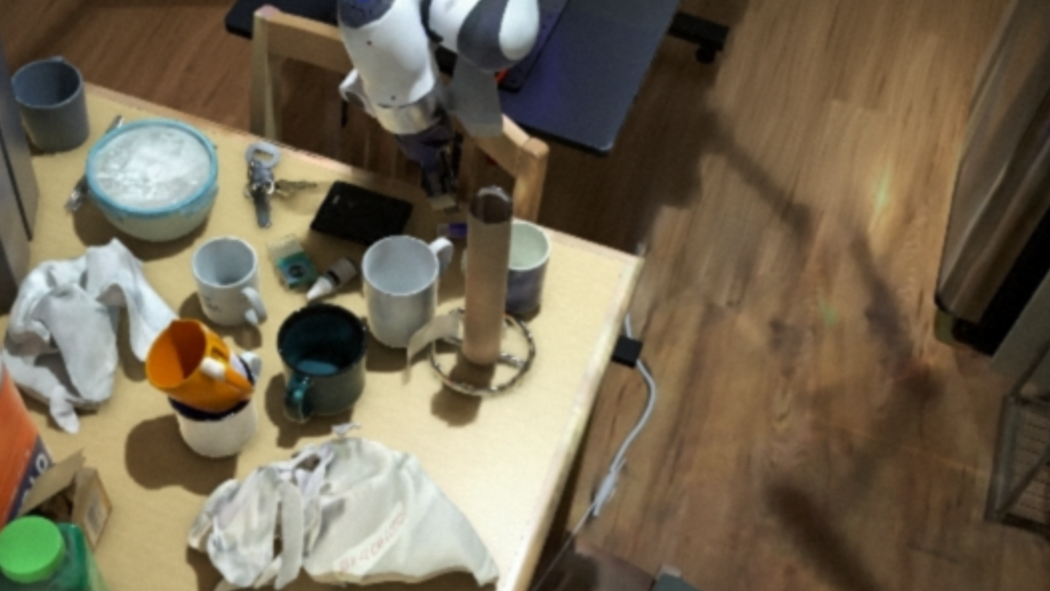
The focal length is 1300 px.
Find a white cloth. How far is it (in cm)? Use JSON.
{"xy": [88, 292], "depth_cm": 156.0}
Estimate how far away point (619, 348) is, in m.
2.570
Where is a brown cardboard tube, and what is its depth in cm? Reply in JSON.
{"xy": [492, 244], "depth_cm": 140.0}
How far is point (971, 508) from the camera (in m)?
2.481
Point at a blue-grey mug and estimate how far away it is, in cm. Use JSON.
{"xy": [52, 86], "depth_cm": 173.4}
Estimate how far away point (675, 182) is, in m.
2.865
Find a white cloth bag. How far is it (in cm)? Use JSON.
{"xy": [344, 530], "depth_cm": 132.3}
